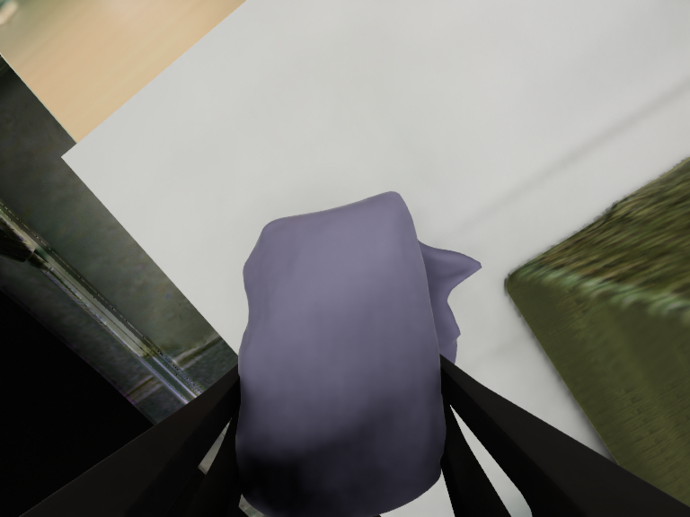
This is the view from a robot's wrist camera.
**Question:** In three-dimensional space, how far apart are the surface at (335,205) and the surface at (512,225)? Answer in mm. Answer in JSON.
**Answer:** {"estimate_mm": 119}

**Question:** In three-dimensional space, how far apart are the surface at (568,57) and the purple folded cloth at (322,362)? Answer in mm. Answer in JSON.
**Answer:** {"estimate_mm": 217}

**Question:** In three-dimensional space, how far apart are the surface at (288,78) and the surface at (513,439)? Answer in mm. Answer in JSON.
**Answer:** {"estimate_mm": 183}

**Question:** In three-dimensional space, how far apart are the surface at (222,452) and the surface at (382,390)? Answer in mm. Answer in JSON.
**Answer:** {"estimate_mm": 59}

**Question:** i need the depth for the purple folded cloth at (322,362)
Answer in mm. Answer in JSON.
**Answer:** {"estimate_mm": 66}

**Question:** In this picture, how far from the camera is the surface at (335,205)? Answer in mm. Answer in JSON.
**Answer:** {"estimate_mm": 155}

